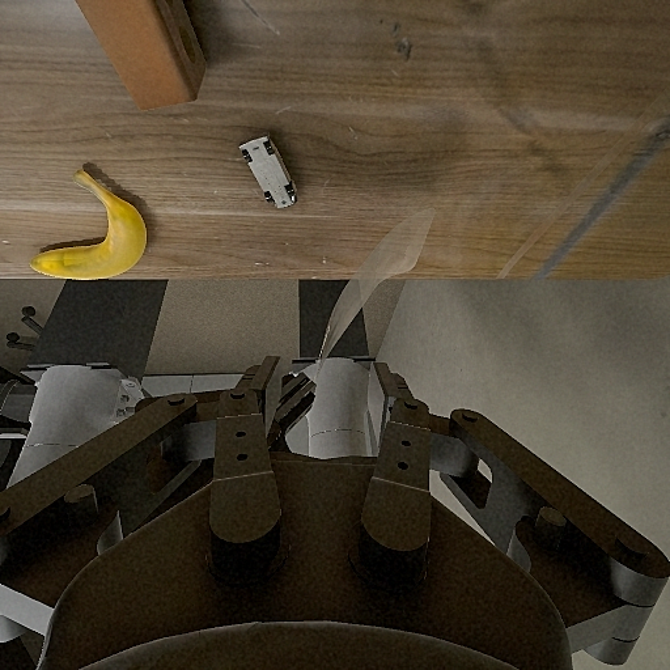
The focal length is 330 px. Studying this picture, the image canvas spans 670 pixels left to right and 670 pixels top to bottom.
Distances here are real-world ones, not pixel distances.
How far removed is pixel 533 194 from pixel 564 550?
39.0cm

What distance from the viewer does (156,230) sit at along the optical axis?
36.8 cm

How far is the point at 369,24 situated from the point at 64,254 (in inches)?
14.54

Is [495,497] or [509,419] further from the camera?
[509,419]

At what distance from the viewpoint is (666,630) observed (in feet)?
1.750

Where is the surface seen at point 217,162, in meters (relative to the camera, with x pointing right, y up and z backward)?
(-0.110, 0.161, -0.307)

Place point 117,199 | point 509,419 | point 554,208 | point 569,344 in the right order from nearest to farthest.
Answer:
1. point 117,199
2. point 554,208
3. point 569,344
4. point 509,419

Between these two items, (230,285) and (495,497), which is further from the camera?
(230,285)

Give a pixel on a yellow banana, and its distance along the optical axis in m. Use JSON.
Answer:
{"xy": [123, 253], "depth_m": 0.346}

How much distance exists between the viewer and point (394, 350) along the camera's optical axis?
2.069 metres

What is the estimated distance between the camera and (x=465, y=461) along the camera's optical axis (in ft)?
0.348

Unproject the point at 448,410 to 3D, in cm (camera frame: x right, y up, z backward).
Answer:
(45.7, -30.3, -132.1)

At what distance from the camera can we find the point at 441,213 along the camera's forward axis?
374mm

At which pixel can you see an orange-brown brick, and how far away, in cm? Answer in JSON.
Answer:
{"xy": [174, 73], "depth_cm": 20.2}

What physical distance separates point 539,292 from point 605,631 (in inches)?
34.51

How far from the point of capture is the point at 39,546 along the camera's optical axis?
0.211 ft

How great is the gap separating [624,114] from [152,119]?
414mm

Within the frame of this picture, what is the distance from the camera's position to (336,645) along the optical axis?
25mm

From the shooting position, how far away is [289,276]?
446 mm
